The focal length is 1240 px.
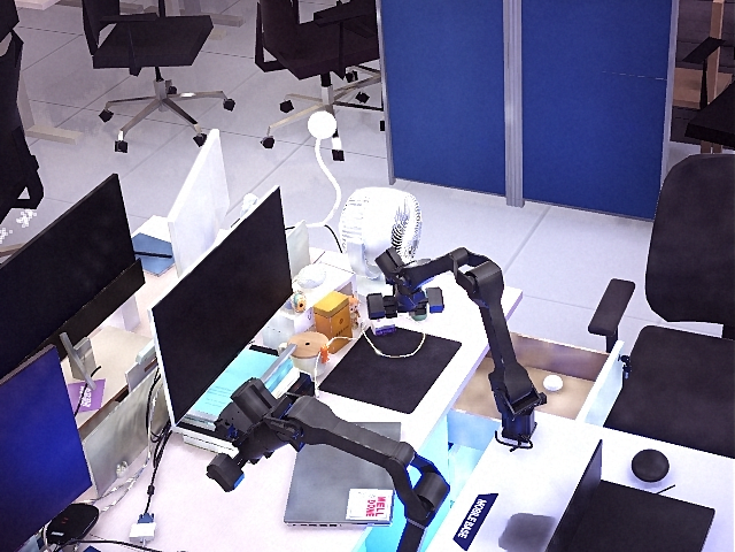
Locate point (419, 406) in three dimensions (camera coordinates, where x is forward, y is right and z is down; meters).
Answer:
(2.885, 0.122, 0.304)

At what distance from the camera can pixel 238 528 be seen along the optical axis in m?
2.595

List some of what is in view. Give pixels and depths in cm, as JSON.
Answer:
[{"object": "black monitor", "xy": [222, 313], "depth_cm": 270.9}, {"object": "black desk mat", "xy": [411, 372], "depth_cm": 299.2}]

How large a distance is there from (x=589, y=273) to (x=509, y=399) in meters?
2.034

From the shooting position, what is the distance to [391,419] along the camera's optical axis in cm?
285.4

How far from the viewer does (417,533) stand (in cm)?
213.9

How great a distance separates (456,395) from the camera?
2929mm

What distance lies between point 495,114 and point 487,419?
2.161 m

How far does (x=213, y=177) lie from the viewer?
10.608ft

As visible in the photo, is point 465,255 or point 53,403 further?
point 465,255

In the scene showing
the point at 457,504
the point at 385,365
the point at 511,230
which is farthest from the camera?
the point at 511,230

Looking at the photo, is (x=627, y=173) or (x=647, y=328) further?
(x=627, y=173)

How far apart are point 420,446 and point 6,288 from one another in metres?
0.962

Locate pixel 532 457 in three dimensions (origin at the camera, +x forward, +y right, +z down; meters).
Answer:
(2.711, 0.361, 0.396)

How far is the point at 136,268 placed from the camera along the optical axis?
9.743 ft

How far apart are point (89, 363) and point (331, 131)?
0.853 m

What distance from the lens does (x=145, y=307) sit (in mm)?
3316

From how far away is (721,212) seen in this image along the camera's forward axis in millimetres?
3351
